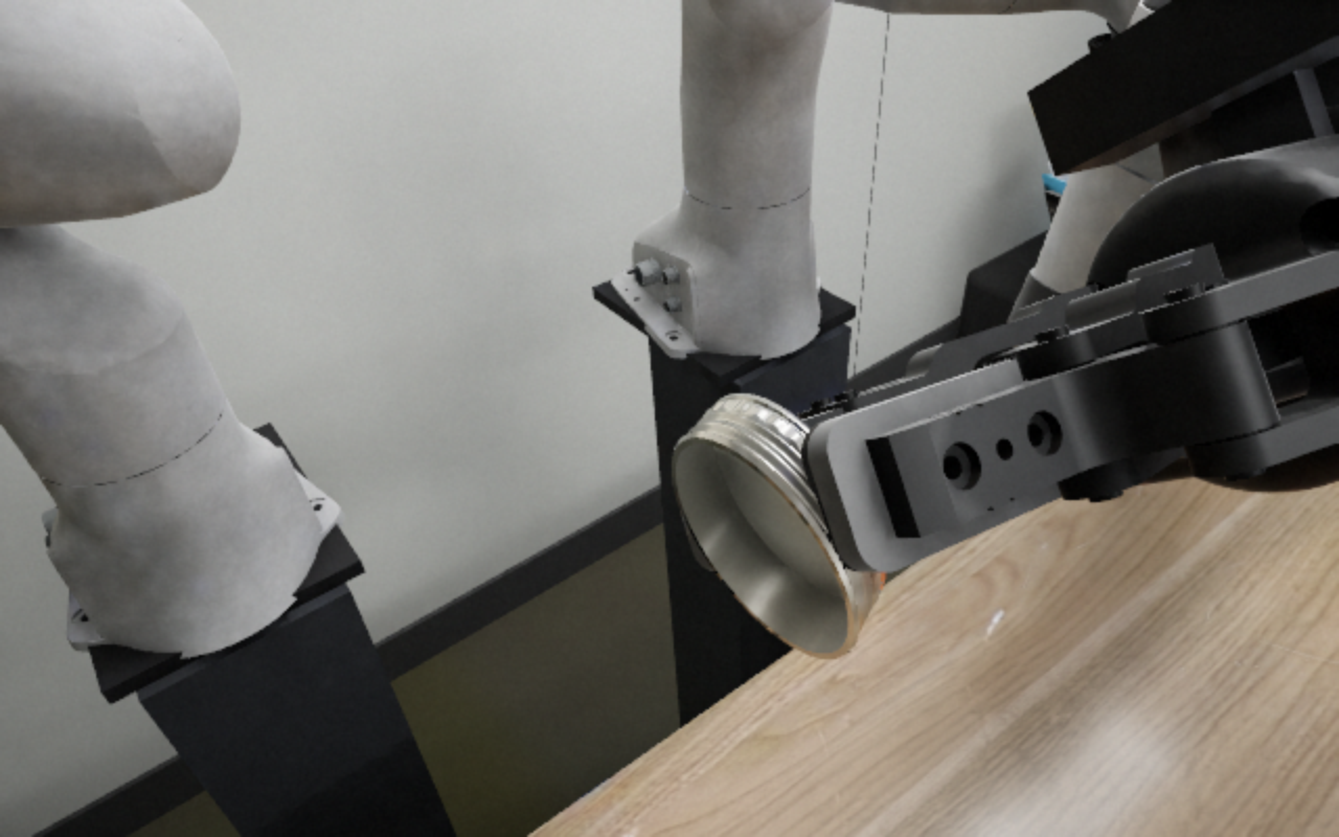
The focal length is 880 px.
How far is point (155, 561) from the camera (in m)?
0.536
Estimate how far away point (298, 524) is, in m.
0.614
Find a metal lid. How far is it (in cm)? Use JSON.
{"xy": [758, 480], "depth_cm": 15.0}
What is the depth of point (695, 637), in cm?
111.8
